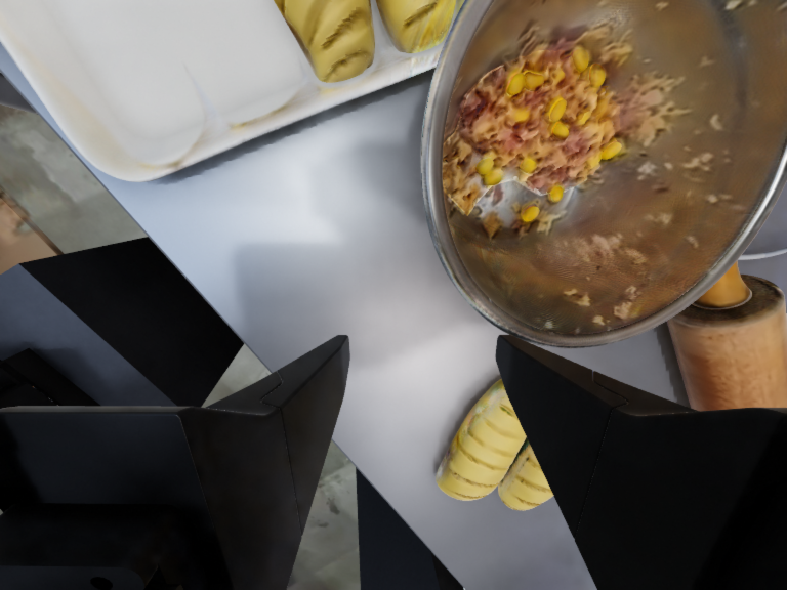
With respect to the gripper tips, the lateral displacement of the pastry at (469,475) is 0.049 m to the right.
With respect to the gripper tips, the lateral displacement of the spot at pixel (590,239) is 0.118 m to the right.
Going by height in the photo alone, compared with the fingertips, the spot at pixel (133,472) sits lower.
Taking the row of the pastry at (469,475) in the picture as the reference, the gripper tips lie above it.
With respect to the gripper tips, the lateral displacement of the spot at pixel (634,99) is 0.123 m to the right.
